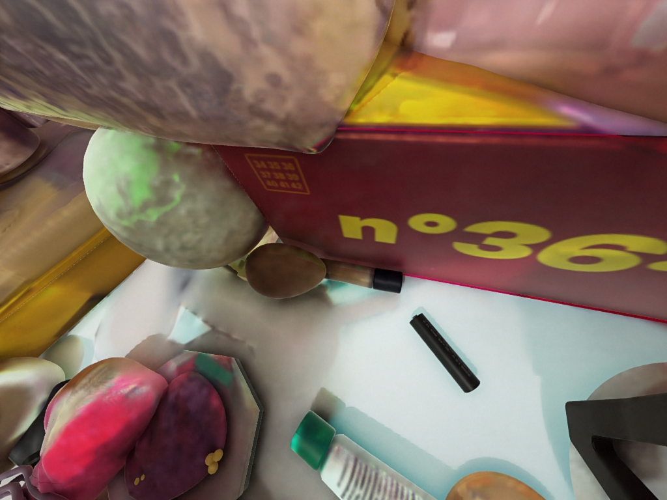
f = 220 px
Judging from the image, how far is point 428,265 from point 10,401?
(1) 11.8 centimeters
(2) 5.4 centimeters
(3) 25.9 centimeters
3
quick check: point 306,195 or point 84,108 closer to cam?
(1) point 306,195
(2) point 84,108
2
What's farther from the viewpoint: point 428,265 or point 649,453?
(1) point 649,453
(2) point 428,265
2
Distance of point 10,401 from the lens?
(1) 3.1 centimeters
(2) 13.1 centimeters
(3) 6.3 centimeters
2
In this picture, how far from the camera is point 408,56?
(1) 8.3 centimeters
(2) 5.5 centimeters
1
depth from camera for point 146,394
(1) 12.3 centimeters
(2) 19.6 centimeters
1
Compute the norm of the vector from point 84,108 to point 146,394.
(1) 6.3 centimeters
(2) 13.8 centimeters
2
